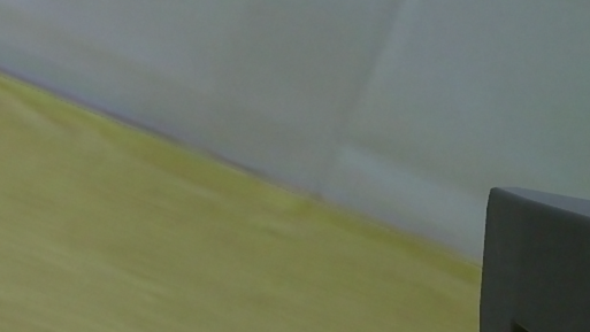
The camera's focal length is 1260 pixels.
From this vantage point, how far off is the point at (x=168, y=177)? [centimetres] 67.6 cm.
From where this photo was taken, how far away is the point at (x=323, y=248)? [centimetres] 67.2 cm.
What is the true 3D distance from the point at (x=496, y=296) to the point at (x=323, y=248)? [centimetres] 56.8 cm.
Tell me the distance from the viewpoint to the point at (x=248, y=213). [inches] 26.6 in.
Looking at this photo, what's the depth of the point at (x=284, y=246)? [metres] 0.667 m.
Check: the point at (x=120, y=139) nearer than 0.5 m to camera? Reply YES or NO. NO.
